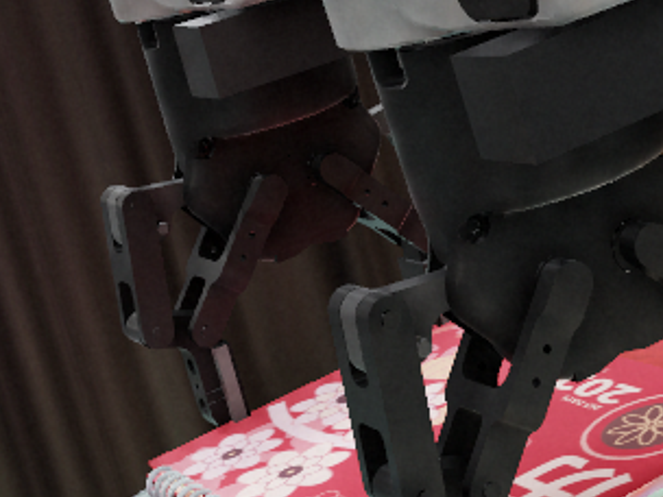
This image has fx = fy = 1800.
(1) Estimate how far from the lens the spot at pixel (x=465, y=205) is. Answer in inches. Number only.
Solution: 17.8
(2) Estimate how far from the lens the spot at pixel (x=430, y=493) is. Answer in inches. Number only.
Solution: 18.0
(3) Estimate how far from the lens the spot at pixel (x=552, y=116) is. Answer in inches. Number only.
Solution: 15.3
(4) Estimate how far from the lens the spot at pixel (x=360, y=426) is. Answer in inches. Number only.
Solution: 18.6
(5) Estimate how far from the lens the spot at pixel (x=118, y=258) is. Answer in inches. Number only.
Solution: 26.6
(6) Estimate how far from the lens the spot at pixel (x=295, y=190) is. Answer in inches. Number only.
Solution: 27.1
